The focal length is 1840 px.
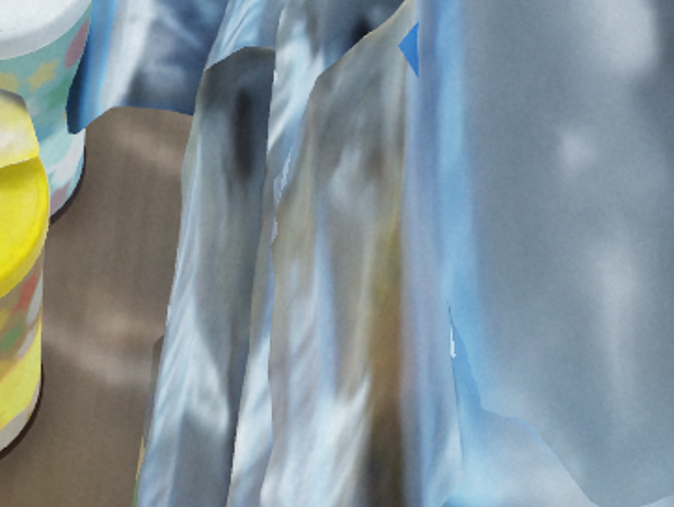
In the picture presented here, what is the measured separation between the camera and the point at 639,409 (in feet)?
0.710

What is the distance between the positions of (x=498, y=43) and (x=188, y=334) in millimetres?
179

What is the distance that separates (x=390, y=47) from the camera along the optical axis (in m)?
0.302

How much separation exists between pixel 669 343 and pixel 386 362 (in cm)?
5.4

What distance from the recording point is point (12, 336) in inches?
17.51

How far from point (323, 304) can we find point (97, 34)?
19.8cm

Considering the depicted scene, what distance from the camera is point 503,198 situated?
0.770 ft

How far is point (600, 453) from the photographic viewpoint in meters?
0.216

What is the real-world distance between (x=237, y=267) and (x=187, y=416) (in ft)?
0.113

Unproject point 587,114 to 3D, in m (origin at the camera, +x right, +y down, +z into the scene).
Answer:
(0.032, -0.018, 0.232)

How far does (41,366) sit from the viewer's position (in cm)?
50.5

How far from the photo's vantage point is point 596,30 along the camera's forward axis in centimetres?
23.6

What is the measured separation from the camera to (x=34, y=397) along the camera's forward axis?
493 mm

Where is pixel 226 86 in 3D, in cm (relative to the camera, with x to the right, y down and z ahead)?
(-2.4, -3.7, 40.6)

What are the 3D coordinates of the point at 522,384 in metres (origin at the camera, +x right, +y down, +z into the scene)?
(0.023, 0.016, 0.226)

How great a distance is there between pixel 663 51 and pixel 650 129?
0.034 ft

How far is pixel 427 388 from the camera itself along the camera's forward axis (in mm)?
242

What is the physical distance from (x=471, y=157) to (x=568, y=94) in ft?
0.054
